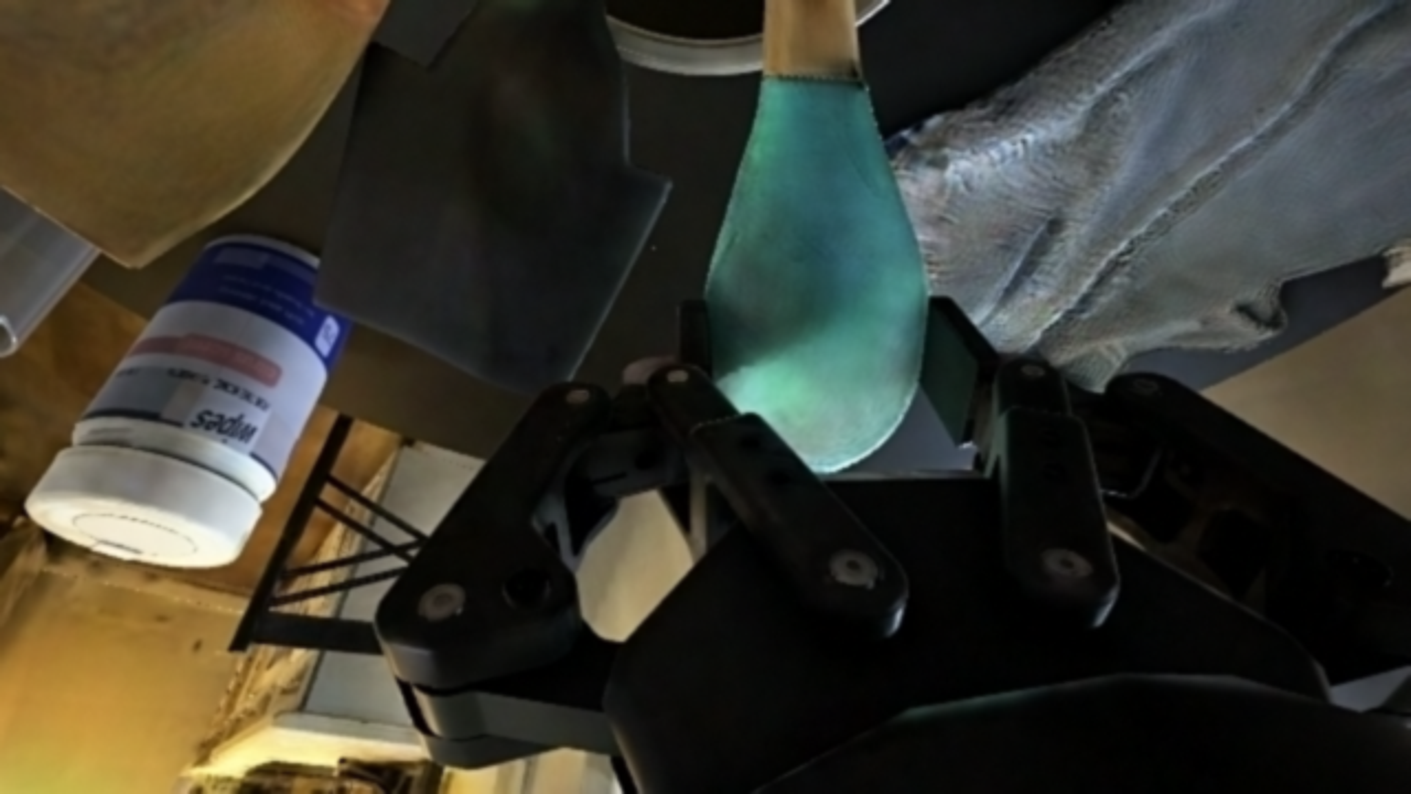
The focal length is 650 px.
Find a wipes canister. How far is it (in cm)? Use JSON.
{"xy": [230, 398], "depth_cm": 40.2}
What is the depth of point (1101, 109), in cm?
33.6
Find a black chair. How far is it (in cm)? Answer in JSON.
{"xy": [314, 636], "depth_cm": 99.4}
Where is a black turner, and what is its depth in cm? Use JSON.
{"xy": [514, 274], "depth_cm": 19.6}
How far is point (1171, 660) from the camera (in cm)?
7.3
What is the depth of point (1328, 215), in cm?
39.9
